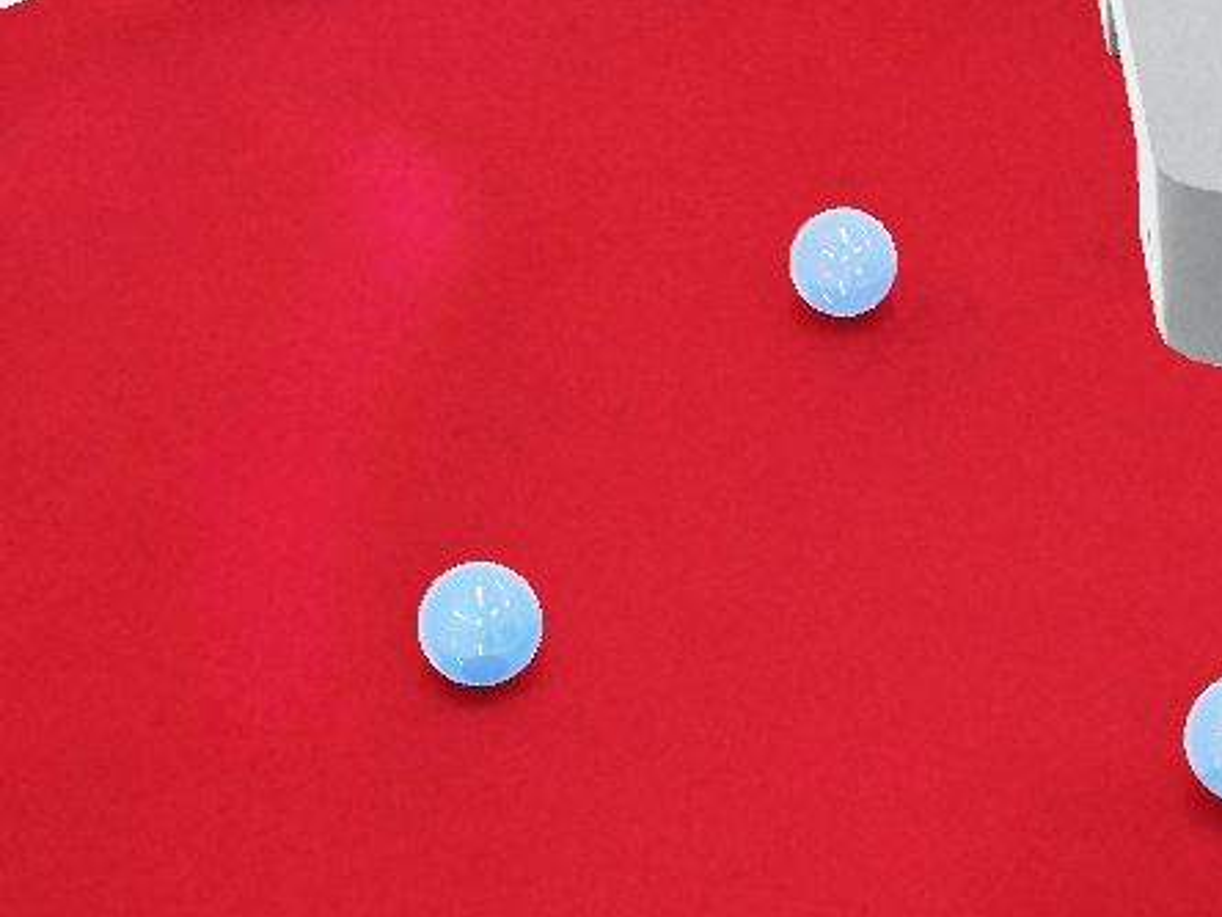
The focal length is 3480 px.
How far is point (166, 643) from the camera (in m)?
0.394
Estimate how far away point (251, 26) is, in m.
0.477
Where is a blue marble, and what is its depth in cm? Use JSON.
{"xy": [494, 640], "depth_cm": 37.8}
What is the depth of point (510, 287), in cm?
44.9
